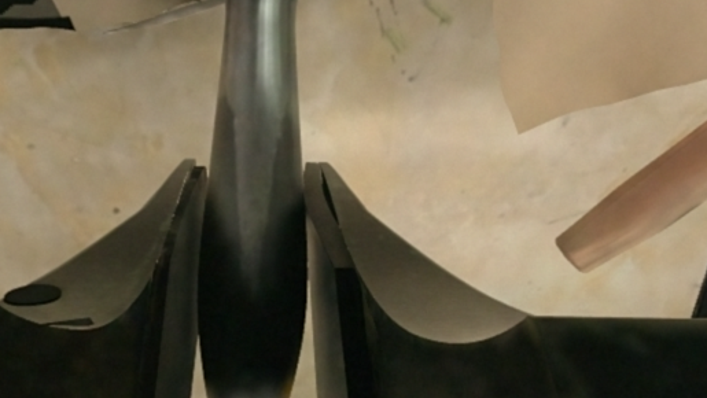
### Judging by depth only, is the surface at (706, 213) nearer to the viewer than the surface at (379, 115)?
No.

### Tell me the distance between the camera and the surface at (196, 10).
Maybe 5.9 inches.

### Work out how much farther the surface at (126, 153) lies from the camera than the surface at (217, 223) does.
The surface at (126, 153) is farther by 4.1 inches.

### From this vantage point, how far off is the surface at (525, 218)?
Close to 10.5 inches.

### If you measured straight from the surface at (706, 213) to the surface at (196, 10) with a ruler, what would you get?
Best guess: 8.7 inches.

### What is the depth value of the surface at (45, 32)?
The depth is 7.7 inches.

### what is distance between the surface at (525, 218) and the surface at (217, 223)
Roughly 6.8 inches.

